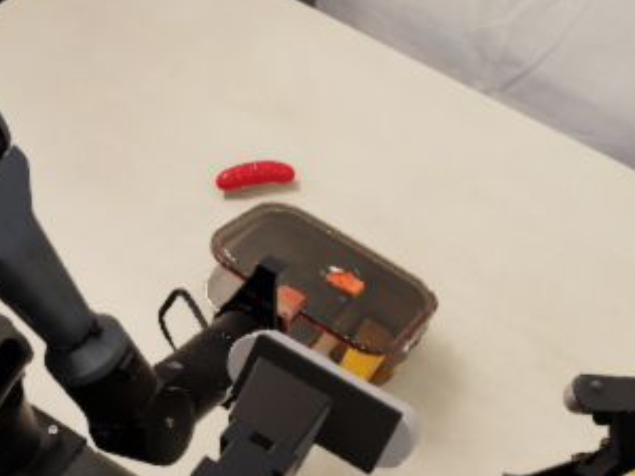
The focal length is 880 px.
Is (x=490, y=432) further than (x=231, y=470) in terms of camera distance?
Yes

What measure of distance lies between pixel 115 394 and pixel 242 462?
0.941 ft

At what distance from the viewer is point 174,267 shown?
1002 millimetres

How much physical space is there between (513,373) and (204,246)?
37.9cm

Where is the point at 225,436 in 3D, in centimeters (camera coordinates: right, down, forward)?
(-3.6, 7.7, 33.8)

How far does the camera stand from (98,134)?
1115 millimetres

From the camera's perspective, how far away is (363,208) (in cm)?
108.6

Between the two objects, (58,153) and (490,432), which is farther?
(58,153)

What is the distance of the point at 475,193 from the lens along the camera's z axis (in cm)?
112.1

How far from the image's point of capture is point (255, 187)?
1.089m

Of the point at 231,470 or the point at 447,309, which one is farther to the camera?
the point at 447,309

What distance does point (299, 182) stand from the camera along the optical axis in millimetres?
1101

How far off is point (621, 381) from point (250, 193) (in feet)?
1.878

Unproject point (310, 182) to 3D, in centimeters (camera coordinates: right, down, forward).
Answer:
(-0.8, -6.7, 110.3)

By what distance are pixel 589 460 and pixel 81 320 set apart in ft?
1.240

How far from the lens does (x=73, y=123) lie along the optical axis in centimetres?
112.2

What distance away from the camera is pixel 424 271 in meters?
1.035
